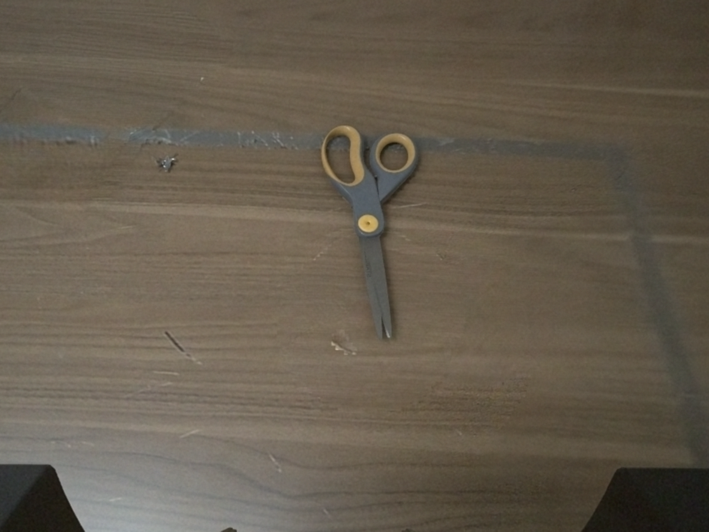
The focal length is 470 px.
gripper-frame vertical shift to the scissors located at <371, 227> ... Up by 3 centimetres.
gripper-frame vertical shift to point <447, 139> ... Up by 9 centimetres.
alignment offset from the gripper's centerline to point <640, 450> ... Right by 22 centimetres; down by 10 centimetres.
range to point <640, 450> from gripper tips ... 29 centimetres.
